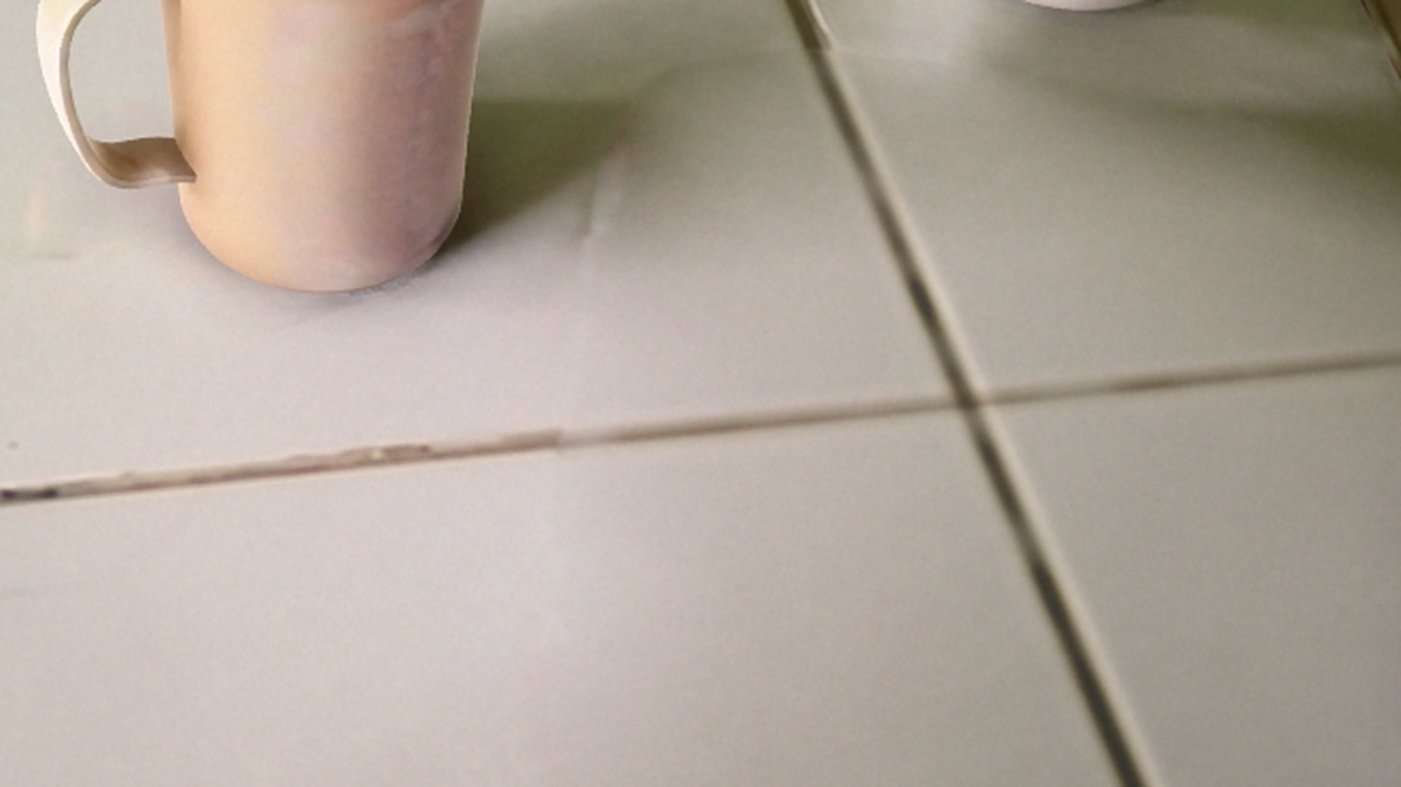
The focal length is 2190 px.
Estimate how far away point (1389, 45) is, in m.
0.69
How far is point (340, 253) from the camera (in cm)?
55.3
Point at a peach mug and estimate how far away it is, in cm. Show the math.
Position in the image: (323, 11)
Edges: (40, 2), (477, 61)
Span in pixels = sqrt((477 - 40)^2 + (61 - 2)^2) = 441 px
True span: about 10.3 cm
Distance from the camera = focal length * true span / span in pixels = 2190 * 10.3 / 441 = 51.1 cm
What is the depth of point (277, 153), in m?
0.53
